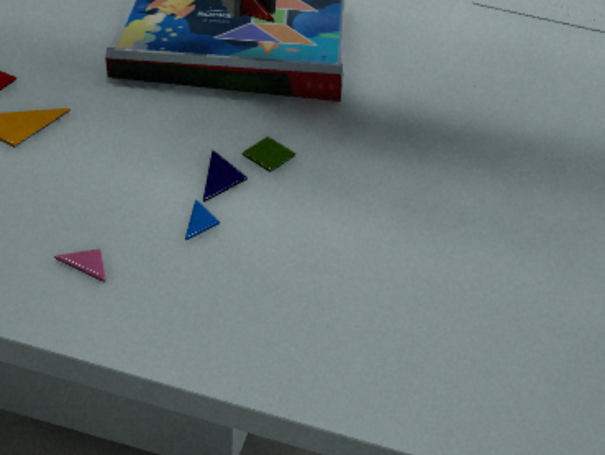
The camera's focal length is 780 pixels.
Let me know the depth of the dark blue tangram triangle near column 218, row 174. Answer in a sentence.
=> The dark blue tangram triangle near column 218, row 174 lies at roughly 57.5 centimetres from the camera.
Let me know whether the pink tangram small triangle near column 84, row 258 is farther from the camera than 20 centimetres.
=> yes
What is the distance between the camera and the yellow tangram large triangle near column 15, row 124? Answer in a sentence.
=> The depth of the yellow tangram large triangle near column 15, row 124 is 59.9 centimetres.
